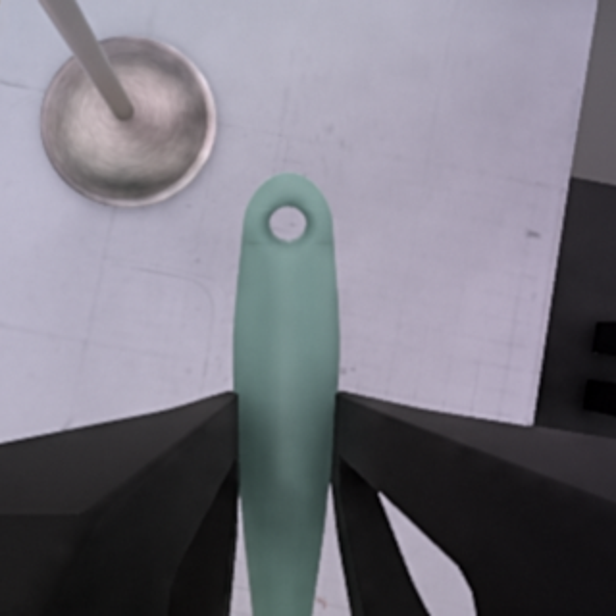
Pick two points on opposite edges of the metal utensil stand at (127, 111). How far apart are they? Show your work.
Real span ≈ 14.6 cm
Edges: (126, 36), (129, 207)
Span in pixels = √((129 − 126)² + (207 − 36)²) = 171 px
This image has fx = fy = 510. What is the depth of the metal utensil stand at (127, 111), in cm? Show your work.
Depth = focal length × real span / span in pixels = 510 × 14.6 / 171 = 43.5 cm
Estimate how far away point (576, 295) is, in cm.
82.7
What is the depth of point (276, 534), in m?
0.09
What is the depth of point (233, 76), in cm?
43.1
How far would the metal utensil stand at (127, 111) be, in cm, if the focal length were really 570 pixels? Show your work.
Depth = focal length × real span / span in pixels = 570 × 14.6 / 171 = 48.7 cm
